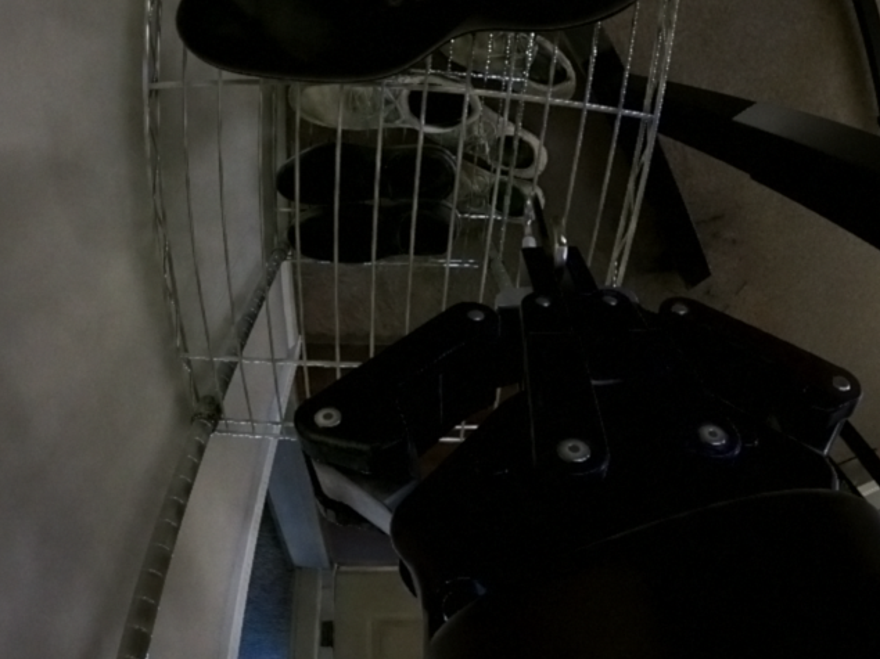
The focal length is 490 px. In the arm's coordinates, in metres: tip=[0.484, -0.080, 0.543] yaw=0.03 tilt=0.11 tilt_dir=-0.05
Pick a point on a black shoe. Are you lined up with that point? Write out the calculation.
Black shoe: pixel (294, 17)
Spot straight below the gripper: (434, 102)
Offset right in the picture ≈ -0.108 m
Offset up in the picture ≈ 0.102 m
Picture right, in the arm's axes = (cos(yaw), sin(yaw)) = (cos(0.03), sin(0.03)) = (1.000, 0.030)
Picture up, in the arm's axes = (-sin(yaw), cos(yaw)) = (-0.030, 1.000)
Move = offset right × picture right + offset up × picture up = -0.108 × (1.000, 0.030) + 0.102 × (-0.030, 1.000) = (-0.111, 0.099) m
Goal = tip + move = (0.484, -0.080) + (-0.111, 0.099) = (0.373, 0.019) m
Length of the move = √((-0.111)² + 0.099²) = 0.149 m
Lined up (within 0.02 m)? 0.149 ≥ 0.02, so no
